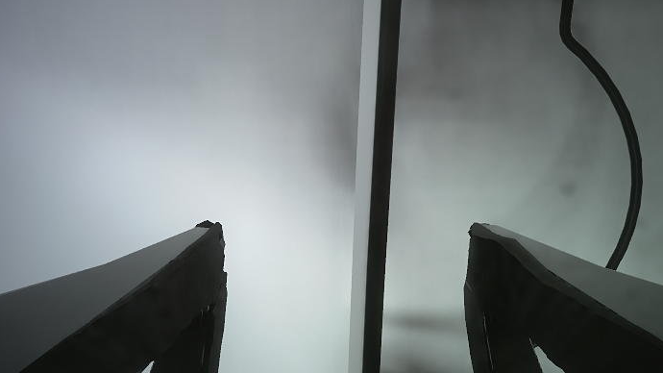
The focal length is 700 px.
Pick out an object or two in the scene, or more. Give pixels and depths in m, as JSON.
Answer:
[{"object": "black dish rack", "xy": [380, 27], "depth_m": 0.075}]

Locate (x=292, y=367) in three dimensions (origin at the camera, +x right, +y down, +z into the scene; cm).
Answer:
(-1.0, 4.5, 17.1)

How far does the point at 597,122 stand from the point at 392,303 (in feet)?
0.204

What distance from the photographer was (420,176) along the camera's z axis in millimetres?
158

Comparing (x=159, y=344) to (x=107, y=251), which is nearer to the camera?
(x=159, y=344)

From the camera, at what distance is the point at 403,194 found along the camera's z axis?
15.9 centimetres

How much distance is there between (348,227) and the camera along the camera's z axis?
16.1cm

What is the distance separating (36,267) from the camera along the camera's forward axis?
165mm

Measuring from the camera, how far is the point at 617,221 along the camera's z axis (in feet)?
0.526

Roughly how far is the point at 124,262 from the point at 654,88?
0.123 meters

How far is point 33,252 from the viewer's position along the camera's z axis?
0.536 feet

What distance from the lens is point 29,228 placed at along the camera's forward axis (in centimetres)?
16.2

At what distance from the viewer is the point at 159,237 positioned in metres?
0.162

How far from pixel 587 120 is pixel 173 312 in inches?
4.36

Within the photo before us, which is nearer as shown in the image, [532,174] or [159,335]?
[159,335]

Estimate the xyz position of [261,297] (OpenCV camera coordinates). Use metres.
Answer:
(-0.017, 0.027, 0.166)

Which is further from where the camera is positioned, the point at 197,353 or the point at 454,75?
the point at 454,75

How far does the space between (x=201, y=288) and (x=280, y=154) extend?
72 millimetres
